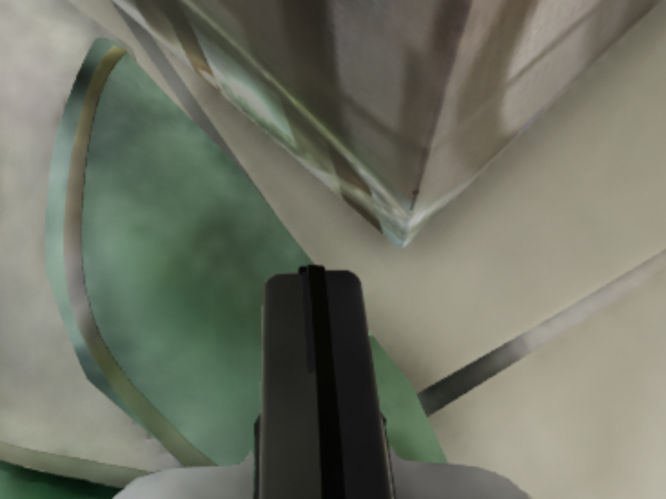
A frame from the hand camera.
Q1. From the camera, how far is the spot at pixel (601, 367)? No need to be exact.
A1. 18 cm.

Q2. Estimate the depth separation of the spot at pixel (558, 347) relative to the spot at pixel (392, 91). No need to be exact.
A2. 4 cm.

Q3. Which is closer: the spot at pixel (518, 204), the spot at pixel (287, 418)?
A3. The spot at pixel (287, 418).

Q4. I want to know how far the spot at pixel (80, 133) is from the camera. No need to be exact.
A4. 15 cm.

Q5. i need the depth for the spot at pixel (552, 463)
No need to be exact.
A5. 17 cm.

